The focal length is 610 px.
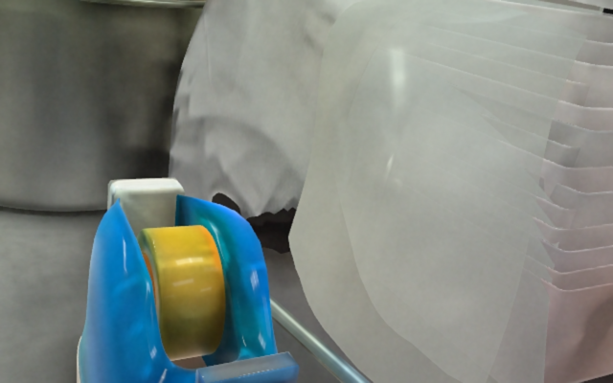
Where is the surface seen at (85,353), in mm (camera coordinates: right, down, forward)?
(-66, 48, 182)

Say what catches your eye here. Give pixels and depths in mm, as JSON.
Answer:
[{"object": "yellow tape roll", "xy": [174, 273], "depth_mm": 164}]

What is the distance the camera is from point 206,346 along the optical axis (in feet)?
0.56

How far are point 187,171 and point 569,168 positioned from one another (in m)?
0.20

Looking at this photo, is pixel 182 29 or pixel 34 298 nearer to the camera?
pixel 34 298

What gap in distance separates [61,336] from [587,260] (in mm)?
184

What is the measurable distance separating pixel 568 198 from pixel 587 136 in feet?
0.06

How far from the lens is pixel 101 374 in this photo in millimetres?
154

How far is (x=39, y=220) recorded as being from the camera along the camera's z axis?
1.025ft

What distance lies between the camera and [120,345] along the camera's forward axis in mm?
148

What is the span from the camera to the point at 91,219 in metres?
0.32

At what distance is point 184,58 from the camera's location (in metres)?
0.32

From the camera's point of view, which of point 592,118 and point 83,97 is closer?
point 592,118

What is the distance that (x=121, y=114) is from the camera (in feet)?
1.03

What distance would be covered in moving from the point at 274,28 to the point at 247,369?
0.18m

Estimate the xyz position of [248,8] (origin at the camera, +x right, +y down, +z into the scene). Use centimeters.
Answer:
(-2.6, -8.2, 27.6)

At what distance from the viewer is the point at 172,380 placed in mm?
139

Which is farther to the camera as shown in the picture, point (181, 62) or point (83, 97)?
point (181, 62)
